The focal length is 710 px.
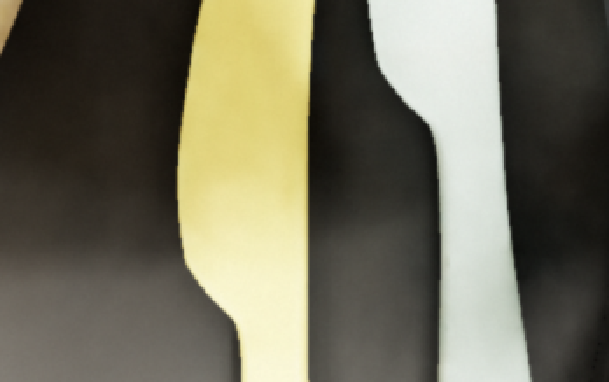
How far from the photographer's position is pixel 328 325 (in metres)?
0.13

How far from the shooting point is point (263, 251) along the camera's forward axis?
12.6cm

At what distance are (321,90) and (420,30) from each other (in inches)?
0.81

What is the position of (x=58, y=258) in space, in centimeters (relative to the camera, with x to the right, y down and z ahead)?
(-4.3, 1.2, 13.1)

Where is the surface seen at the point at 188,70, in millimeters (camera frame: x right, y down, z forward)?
(-20, -21, 128)

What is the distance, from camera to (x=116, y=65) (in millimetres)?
128

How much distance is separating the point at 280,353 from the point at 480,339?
0.04 m

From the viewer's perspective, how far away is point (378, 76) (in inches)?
5.07

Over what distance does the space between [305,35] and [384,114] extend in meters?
0.02

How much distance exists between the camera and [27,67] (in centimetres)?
12.8

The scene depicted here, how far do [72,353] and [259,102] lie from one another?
0.06 m

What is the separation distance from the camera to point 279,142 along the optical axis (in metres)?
0.12

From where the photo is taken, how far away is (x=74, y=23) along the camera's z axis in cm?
12.7

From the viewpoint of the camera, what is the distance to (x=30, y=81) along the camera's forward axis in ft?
0.42
